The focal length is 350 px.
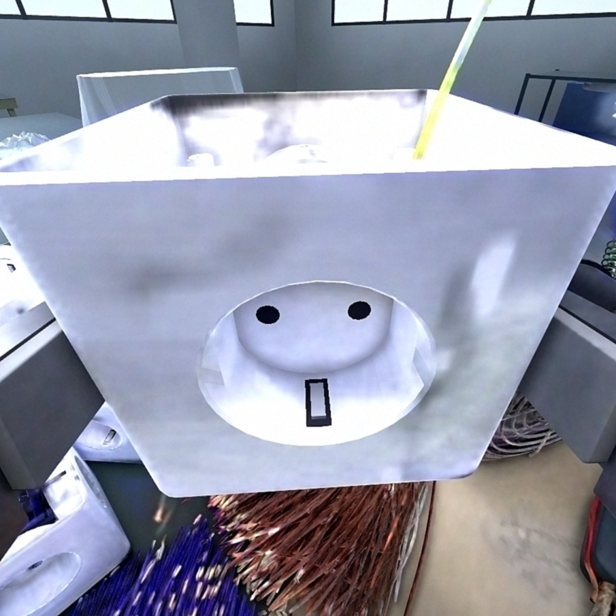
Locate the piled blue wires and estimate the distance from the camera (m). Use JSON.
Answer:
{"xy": [206, 594], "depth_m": 0.205}

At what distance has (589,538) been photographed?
211 millimetres

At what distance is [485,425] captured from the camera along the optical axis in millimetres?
68

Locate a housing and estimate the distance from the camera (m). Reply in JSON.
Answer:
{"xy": [297, 325], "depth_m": 0.074}

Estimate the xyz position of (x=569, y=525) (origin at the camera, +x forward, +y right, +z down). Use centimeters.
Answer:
(23.4, 18.0, 14.9)

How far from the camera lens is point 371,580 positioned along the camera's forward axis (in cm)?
21.1

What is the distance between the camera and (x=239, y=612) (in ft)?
0.662

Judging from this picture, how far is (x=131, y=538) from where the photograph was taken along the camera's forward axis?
24.0 cm

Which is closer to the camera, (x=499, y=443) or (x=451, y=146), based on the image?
(x=451, y=146)

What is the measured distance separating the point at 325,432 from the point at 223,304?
0.038 meters

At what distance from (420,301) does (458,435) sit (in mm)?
37

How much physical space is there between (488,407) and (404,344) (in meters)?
0.020

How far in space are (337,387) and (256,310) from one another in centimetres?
2.6

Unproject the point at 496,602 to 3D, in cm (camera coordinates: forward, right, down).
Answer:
(20.5, 11.2, 17.4)

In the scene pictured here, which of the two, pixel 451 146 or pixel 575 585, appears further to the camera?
pixel 575 585

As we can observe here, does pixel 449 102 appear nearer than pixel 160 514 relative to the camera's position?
Yes

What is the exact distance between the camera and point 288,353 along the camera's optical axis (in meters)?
0.079

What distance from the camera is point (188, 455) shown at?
0.230ft

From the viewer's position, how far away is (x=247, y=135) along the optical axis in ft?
0.335

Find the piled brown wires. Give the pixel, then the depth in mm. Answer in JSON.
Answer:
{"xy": [380, 580], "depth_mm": 213}
